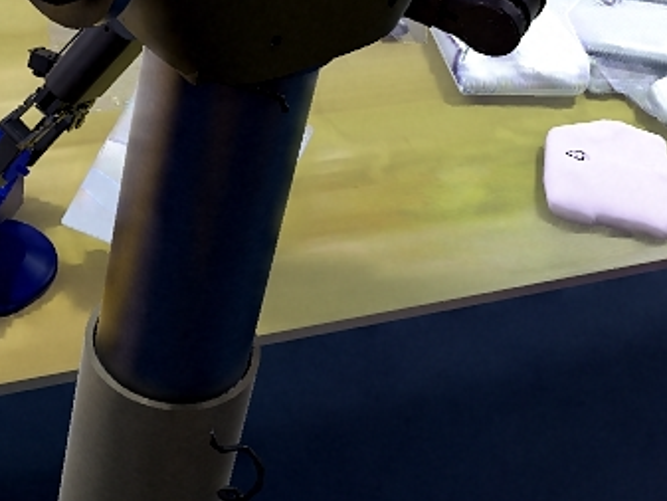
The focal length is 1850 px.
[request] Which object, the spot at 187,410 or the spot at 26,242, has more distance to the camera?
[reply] spot at 26,242
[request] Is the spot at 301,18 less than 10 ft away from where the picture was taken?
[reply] Yes.
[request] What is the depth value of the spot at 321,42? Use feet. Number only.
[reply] 4.3
